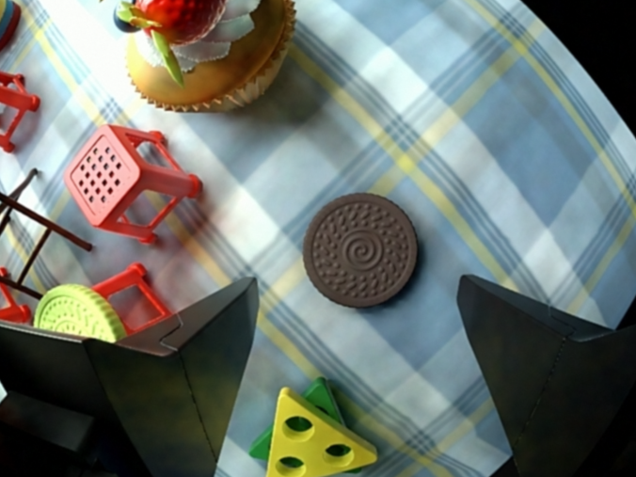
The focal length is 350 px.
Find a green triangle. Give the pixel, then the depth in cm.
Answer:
(321, 398), 13.5 cm

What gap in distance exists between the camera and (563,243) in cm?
13.8

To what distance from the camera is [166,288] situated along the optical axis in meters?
0.145

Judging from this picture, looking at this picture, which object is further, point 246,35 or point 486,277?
point 486,277

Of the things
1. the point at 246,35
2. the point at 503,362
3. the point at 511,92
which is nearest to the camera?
the point at 503,362

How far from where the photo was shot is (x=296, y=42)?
14.0 centimetres

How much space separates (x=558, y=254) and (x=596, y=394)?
0.115 metres

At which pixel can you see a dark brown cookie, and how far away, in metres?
(355,250), 0.133 metres

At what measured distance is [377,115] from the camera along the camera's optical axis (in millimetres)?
139

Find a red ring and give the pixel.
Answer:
(17, 13)

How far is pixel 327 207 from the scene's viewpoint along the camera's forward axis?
0.133m

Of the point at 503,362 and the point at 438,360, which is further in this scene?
the point at 438,360

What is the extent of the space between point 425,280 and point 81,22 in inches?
9.23

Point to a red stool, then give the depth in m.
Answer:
(105, 218), 0.104 m

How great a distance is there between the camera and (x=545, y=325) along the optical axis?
0.062 m

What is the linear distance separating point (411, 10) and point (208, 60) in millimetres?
102

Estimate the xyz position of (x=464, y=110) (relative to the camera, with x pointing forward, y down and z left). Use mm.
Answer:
(138, -57, -65)

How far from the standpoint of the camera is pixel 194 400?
63 millimetres

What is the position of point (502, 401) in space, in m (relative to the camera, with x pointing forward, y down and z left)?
(0.076, 0.043, -0.048)

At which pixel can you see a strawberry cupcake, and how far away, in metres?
(177, 26), 0.075 metres

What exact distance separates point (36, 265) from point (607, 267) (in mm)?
306

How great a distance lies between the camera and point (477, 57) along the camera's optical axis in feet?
0.451

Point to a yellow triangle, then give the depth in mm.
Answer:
(303, 442), 128 mm
